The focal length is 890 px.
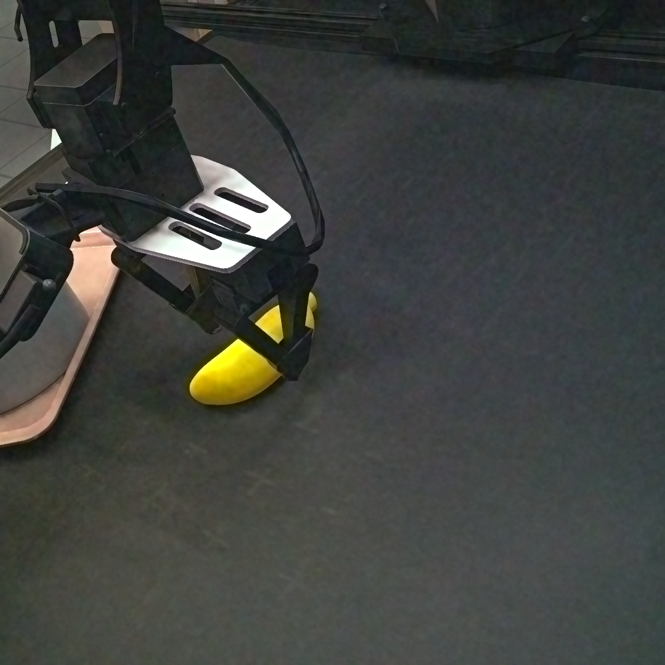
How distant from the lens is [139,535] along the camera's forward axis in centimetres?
46.4

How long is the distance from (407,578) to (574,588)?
0.242 feet

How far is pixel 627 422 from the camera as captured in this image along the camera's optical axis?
1.449 ft

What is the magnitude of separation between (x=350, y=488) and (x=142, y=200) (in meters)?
0.178

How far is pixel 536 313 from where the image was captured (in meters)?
0.513

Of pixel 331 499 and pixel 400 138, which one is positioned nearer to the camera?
pixel 331 499

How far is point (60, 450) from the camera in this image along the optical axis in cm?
52.5

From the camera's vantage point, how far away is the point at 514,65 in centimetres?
73.1

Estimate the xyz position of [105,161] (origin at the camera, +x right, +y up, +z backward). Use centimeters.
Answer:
(-10.0, 7.5, -39.4)

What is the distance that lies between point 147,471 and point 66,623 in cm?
9.3

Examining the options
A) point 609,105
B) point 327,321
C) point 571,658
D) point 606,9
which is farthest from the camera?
point 606,9

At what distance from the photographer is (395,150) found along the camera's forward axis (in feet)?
2.222

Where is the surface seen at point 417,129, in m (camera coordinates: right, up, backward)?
(0.066, 0.157, -0.692)

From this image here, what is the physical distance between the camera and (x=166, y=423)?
0.520m

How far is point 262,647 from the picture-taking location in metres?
0.400

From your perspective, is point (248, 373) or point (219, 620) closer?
point (219, 620)

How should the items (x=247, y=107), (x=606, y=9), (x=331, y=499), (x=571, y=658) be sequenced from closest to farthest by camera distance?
(x=571, y=658)
(x=331, y=499)
(x=606, y=9)
(x=247, y=107)

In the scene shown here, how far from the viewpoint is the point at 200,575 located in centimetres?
43.7

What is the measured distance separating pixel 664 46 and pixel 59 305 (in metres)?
0.470

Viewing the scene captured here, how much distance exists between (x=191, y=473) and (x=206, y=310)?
101 millimetres

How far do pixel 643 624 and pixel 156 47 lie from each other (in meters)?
0.309

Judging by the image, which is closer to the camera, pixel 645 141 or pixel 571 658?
pixel 571 658

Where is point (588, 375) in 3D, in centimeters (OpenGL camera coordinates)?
(13.5, -2.2, -47.0)
